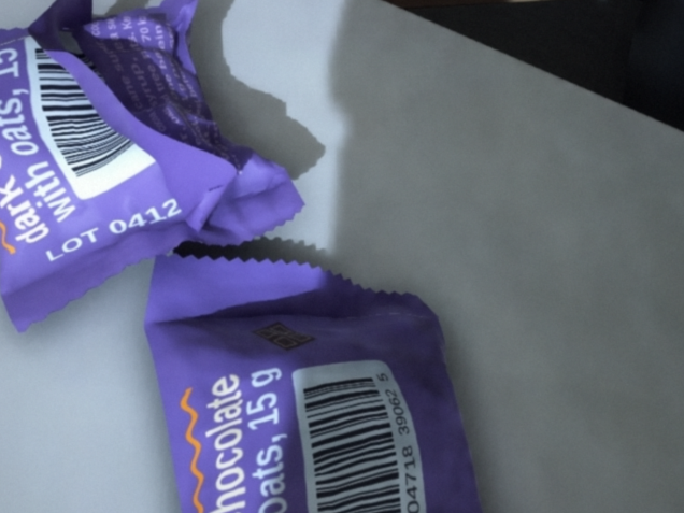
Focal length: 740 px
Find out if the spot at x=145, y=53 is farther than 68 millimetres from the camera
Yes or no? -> yes
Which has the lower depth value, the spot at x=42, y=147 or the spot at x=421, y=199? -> spot at x=42, y=147
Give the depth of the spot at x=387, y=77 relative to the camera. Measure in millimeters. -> 173
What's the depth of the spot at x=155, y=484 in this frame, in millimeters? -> 106
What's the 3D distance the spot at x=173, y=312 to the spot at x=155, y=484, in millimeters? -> 27
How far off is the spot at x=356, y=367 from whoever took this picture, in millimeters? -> 105
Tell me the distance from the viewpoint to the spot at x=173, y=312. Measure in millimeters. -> 118
